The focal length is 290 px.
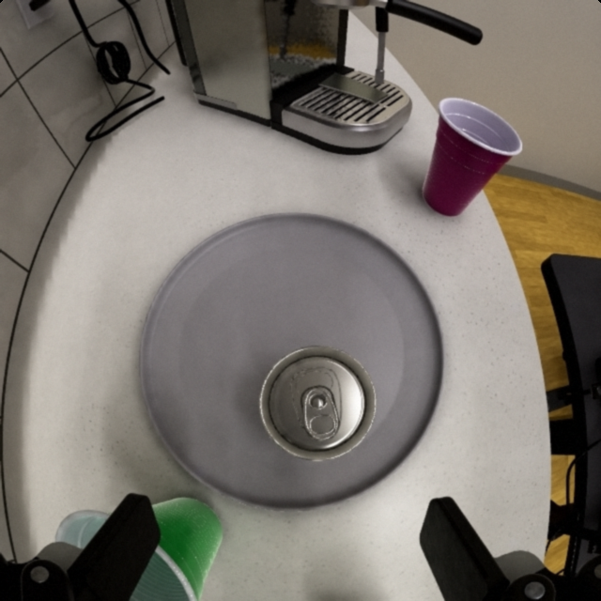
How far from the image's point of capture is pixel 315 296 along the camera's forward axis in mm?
257

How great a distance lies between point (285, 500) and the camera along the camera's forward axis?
18.6 centimetres

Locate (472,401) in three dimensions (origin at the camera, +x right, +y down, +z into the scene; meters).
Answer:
(0.156, 0.091, 0.221)

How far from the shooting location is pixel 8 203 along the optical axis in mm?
229

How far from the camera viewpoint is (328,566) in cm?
16.9

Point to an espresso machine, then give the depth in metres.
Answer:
(270, 78), 0.293 metres

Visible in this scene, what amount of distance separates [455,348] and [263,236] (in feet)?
0.699

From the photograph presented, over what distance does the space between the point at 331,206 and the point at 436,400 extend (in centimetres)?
21.9

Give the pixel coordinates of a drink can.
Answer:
(305,383)

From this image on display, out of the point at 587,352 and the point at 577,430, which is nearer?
the point at 577,430

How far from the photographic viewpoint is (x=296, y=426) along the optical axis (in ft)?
0.403

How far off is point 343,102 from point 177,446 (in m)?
0.425

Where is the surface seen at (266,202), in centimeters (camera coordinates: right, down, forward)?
(-3.8, -10.8, 30.7)

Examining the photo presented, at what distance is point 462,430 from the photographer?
211mm

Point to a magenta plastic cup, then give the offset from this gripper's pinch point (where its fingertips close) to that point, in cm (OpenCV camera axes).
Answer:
(469, 162), offset (15.8, -19.3, 13.5)

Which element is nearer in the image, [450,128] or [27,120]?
[450,128]

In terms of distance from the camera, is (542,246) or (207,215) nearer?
(207,215)

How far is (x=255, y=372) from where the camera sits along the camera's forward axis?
9.12 inches

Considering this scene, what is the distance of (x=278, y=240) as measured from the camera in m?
0.278

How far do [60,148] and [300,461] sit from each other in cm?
54.7
